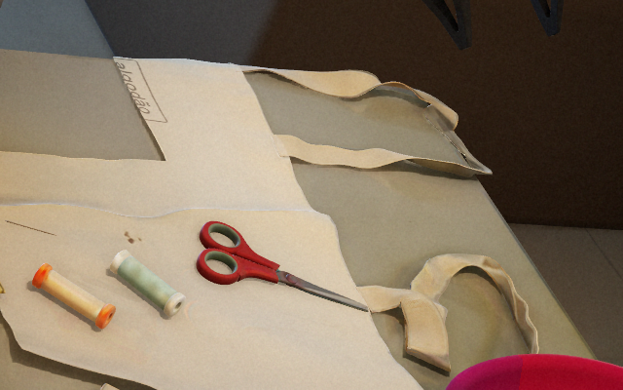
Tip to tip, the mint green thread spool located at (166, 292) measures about 0.2 feet.
